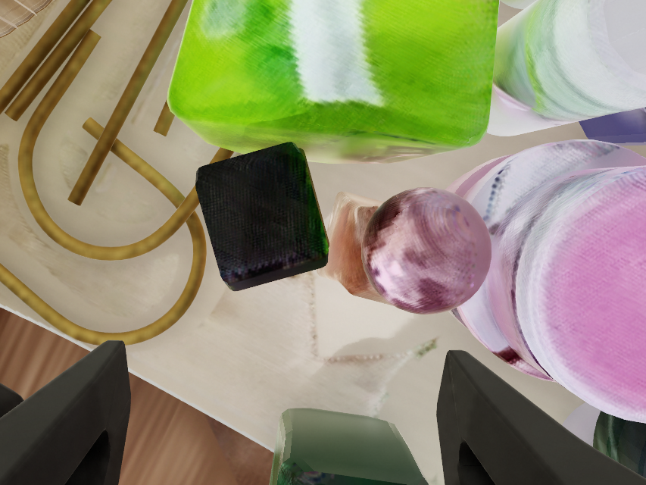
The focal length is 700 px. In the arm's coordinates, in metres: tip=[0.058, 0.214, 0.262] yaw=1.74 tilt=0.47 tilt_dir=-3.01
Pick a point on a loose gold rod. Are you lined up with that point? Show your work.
Loose gold rod: at (160, 42)
Going straight down, the gripper lands at: (276, 266)
Offset right in the image ~ -0.046 m
Offset up in the image ~ 0.085 m
Image right, in the arm's axes = (cos(yaw), sin(yaw)) = (cos(1.74), sin(1.74)) = (-0.168, 0.986)
Image up, in the arm's axes = (-sin(yaw), cos(yaw)) = (-0.986, -0.168)
Move = offset right * image right + offset up * image up = -0.046 * (-0.168, 0.986) + 0.085 * (-0.986, -0.168) = (-0.076, -0.060) m
New position = tip + move = (0.058, 0.214) + (-0.076, -0.060) = (-0.018, 0.154) m
Distance to move = sqrt((-0.076)**2 + (-0.060)**2) = 0.097 m
Lined up (within 0.02 m)? 0.097 >= 0.02, so no
